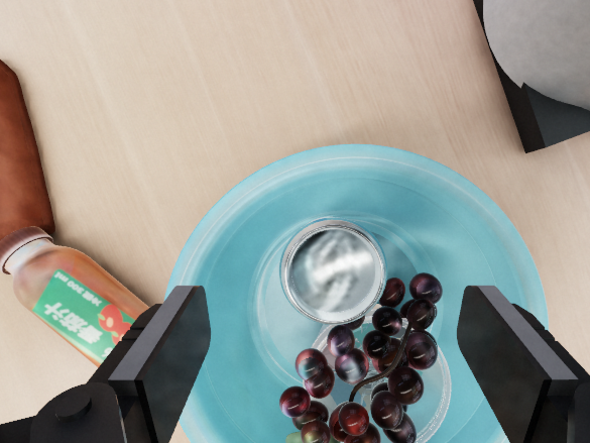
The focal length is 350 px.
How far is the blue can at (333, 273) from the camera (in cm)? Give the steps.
Physical size: about 5.0 cm
Endpoints: (333, 216), (333, 324)
Size in the image = 324 - 216 = 108 px
Depth = focal length * physical size / size in the image = 350 * 5.0 / 108 = 16.2 cm
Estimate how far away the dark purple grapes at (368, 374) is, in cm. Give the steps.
Physical size: about 7.2 cm
Endpoints: (296, 356), (423, 389)
Size in the image = sqrt((423 - 296)^2 + (389 - 356)^2) = 131 px
Depth = focal length * physical size / size in the image = 350 * 7.2 / 131 = 19.2 cm
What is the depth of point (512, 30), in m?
0.23
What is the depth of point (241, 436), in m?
0.23
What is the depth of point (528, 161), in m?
0.28
